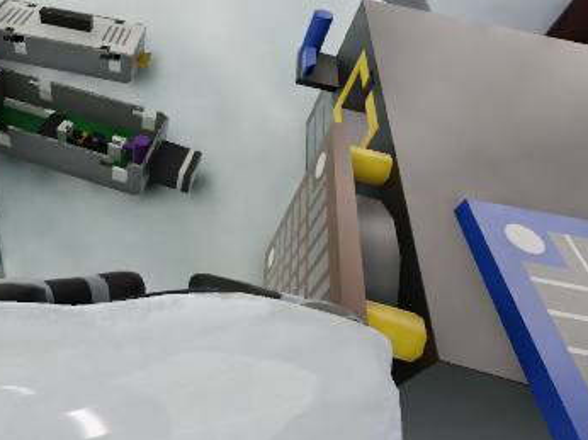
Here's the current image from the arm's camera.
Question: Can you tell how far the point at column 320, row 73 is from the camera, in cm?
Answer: 34.1 centimetres.

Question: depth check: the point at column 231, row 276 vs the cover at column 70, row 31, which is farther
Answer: The cover at column 70, row 31.

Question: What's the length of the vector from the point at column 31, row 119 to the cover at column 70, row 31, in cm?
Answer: 11.2 centimetres.

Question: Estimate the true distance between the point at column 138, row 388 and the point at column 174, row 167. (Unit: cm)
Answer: 28.5 centimetres.

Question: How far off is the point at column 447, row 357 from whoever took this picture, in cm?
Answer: 15.2 centimetres.

